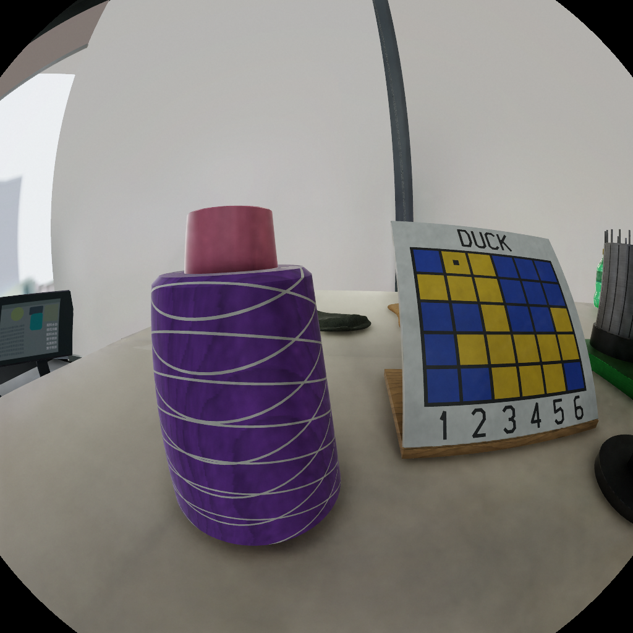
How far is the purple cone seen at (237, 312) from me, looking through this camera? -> 5.4 centimetres.
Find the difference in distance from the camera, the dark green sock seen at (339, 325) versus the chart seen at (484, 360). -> 19.1 centimetres.
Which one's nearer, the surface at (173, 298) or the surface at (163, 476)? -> The surface at (173, 298).
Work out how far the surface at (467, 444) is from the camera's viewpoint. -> 10.8 centimetres.
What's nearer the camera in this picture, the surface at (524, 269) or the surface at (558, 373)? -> The surface at (558, 373).
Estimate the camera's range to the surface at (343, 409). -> 15.9 centimetres.
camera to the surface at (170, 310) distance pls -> 5.4 centimetres.
